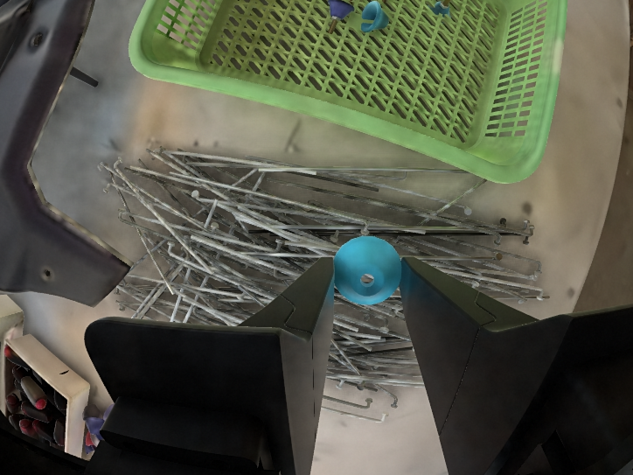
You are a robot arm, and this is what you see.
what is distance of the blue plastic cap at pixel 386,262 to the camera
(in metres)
0.101 m, roughly.
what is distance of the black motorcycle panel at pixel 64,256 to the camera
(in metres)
0.185 m, roughly.
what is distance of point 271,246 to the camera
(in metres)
0.240 m, roughly.
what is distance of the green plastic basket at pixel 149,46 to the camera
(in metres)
0.177 m, roughly.
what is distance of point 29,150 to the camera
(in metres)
0.169 m, roughly.
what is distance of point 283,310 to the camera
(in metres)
0.068 m, roughly.
